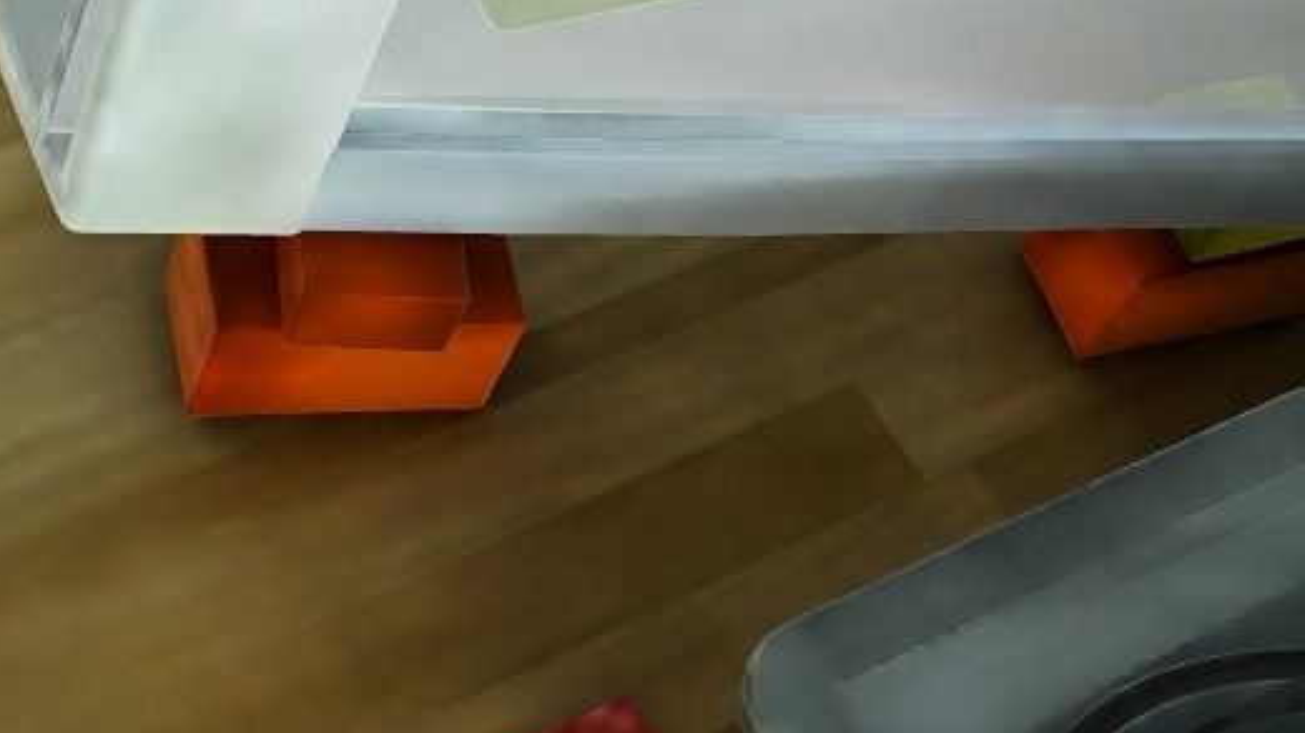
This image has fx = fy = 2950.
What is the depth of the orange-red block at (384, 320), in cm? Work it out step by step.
Physical size ≈ 6.8 cm
Endpoints: (173, 325), (524, 318)
Size in pixels = √((524 - 173)² + (325 - 318)²) = 351 px
Distance from the camera = focal length · physical size / size in pixels = 2950 · 6.8 / 351 = 57.2 cm
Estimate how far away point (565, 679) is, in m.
0.57
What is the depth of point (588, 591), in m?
0.58
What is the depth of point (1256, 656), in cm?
44.6
